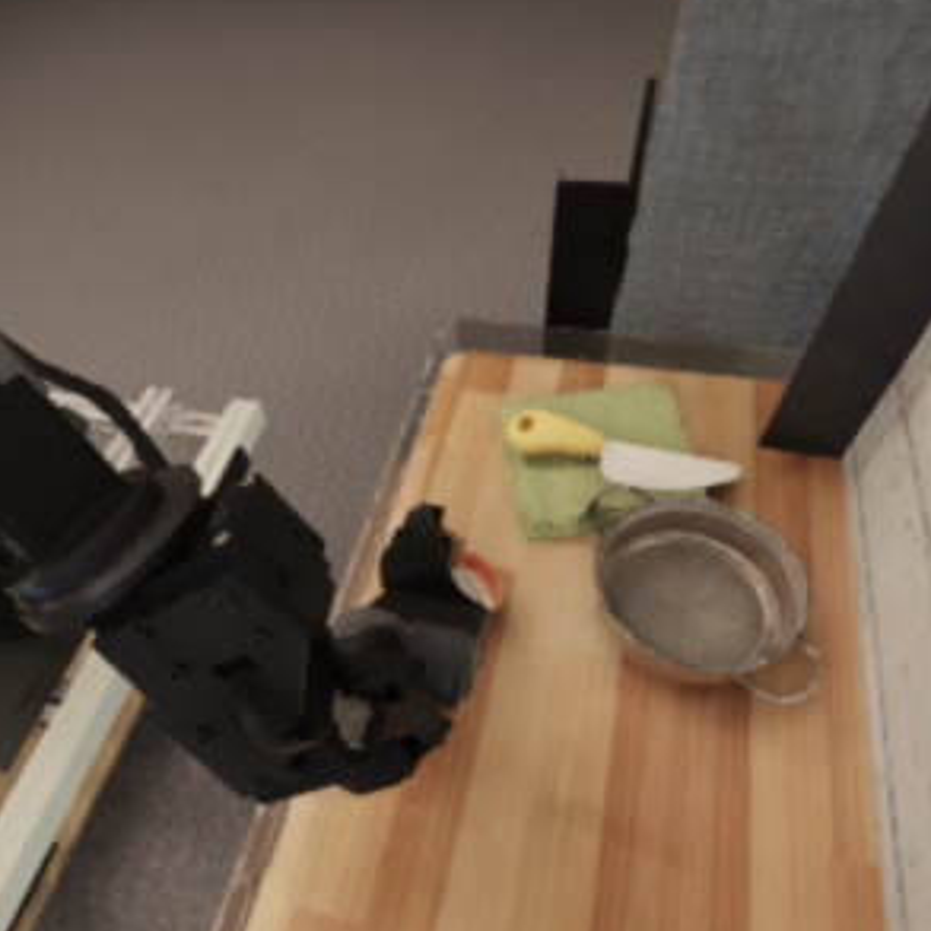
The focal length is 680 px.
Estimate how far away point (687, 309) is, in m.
0.44
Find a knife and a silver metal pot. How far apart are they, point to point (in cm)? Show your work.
Knife: pixel (697, 475), depth ≈ 38.8 cm
Silver metal pot: pixel (700, 586), depth ≈ 35.9 cm
Difference across the image ≈ 6.2 cm
Depth difference = 38.8 − 35.9 = 2.9 cm
Straight-line distance = √(difference across the image² + depth difference²) = √(6.2² + 2.9²) = 6.8 cm
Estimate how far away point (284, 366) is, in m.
1.40
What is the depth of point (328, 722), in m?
0.18
